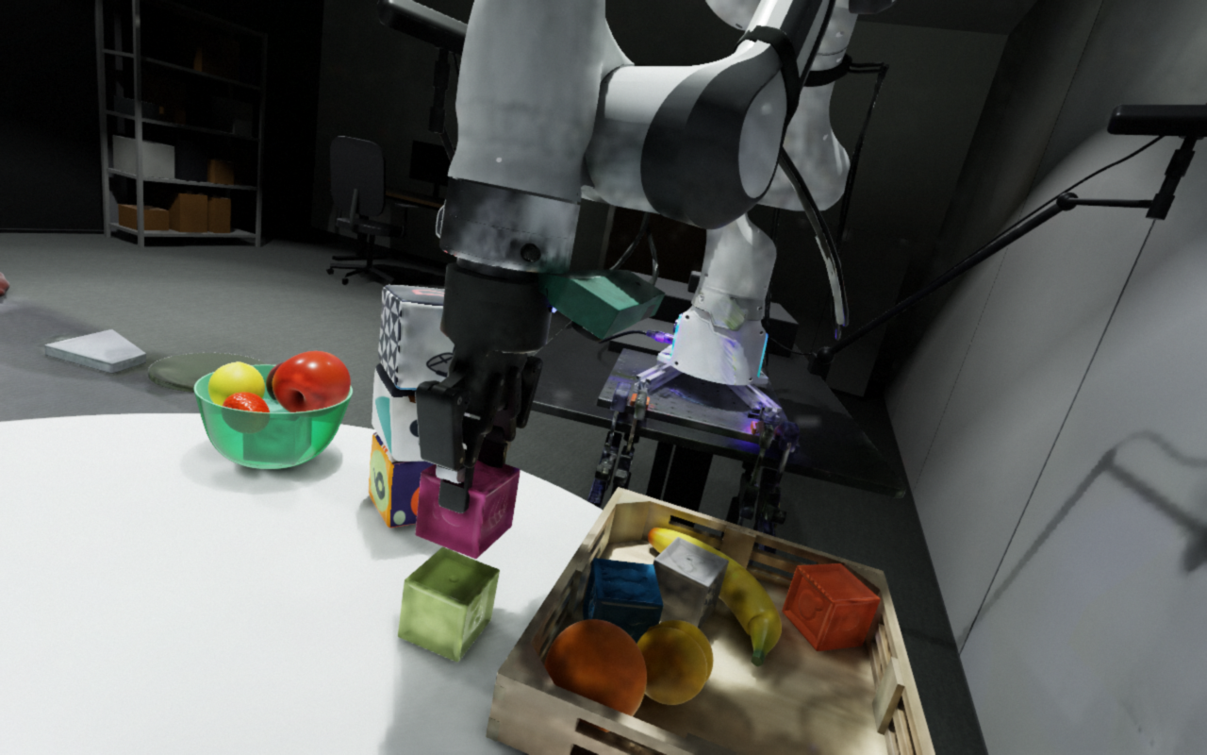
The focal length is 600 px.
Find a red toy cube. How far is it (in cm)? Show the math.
Pixel: (848, 612)
Edges: (813, 647), (844, 567)
Span in pixels = sqrt((844 - 813)**2 + (647 - 567)**2) = 86 px
Real span ~ 8.3 cm
Depth = focal length * real span / span in pixels = 600 * 8.3 / 86 = 57.9 cm
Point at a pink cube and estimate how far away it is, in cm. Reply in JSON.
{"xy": [498, 493], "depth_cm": 45.3}
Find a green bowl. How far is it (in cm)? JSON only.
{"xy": [255, 448], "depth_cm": 61.6}
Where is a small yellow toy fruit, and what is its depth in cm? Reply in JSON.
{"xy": [671, 652], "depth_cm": 42.7}
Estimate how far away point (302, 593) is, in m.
0.49
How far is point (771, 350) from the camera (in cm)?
153.6
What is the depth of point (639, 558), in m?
0.62
